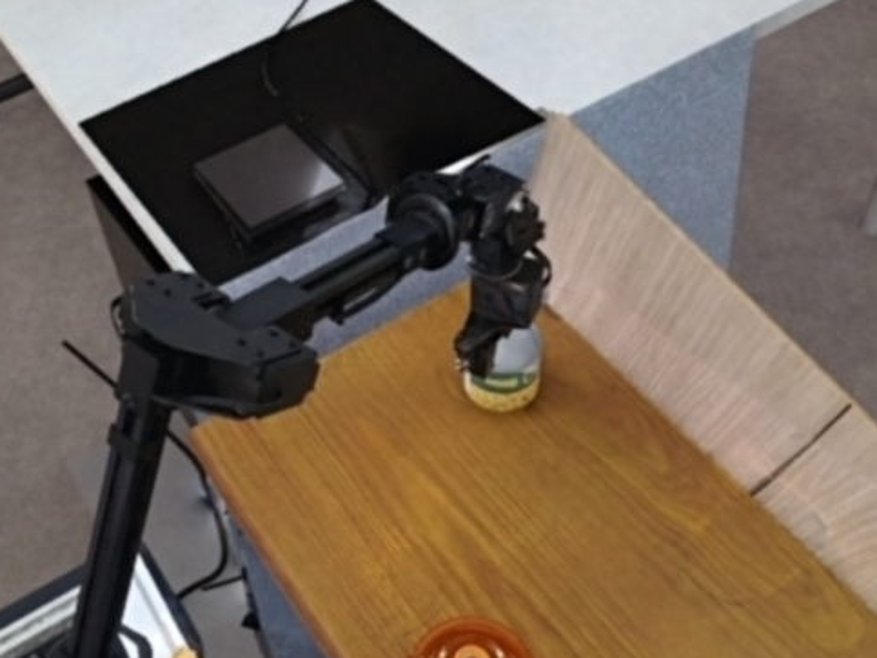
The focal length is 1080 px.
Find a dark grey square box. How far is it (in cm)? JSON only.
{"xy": [269, 206], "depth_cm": 108.2}
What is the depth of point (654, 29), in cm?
126.0
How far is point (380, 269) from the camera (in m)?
0.659
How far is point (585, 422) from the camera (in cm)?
92.1
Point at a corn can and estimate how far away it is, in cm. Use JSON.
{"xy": [523, 386], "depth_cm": 91.3}
